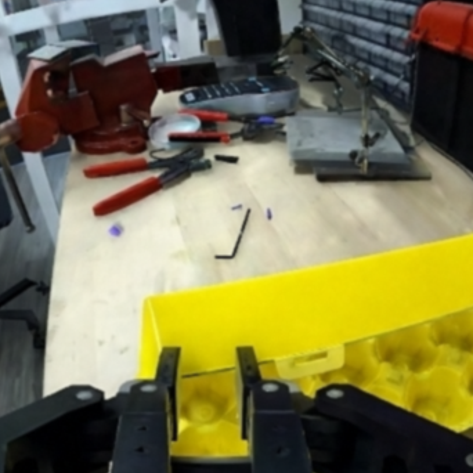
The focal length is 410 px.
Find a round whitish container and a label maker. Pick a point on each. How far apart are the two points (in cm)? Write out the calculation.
Round whitish container: at (163, 129), depth ≈ 63.1 cm
Label maker: at (239, 93), depth ≈ 63.8 cm
Offset across the image ≈ 13.6 cm
Depth offset = 63.8 - 63.1 = 0.7 cm
Distance = sqrt(offset across the image^2 + depth offset^2) = sqrt(13.6^2 + 0.7^2) = 13.6 cm
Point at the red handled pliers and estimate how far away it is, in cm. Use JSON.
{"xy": [155, 186], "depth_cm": 49.2}
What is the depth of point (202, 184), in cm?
50.0
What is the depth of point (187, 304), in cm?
17.8
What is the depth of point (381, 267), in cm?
18.4
